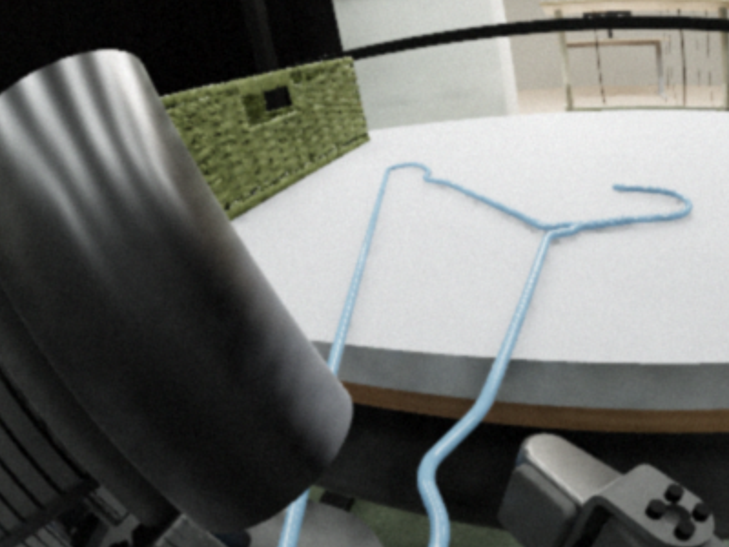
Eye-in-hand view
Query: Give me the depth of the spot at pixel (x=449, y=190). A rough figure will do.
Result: approx. 31 cm
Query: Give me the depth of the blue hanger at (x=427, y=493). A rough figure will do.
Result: approx. 10 cm
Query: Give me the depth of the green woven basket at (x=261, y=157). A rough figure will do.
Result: approx. 40 cm
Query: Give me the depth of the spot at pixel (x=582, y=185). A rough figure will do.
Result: approx. 26 cm
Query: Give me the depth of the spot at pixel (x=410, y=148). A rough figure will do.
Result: approx. 47 cm
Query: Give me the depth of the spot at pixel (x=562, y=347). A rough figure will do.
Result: approx. 14 cm
